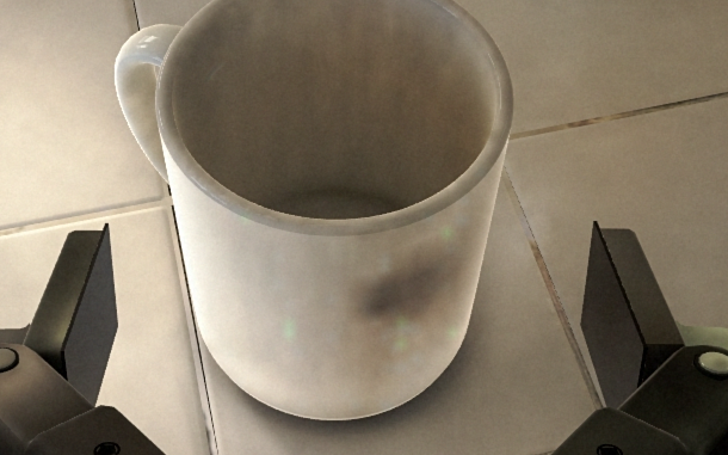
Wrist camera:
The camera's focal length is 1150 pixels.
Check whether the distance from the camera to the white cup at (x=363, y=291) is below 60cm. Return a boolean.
true
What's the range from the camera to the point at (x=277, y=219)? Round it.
25cm
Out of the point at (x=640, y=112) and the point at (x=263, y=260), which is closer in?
the point at (x=263, y=260)
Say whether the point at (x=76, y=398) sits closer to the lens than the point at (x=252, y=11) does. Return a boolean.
true
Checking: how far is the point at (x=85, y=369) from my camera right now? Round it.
18cm
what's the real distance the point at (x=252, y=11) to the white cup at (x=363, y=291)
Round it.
8cm
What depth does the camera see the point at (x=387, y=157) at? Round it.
35cm
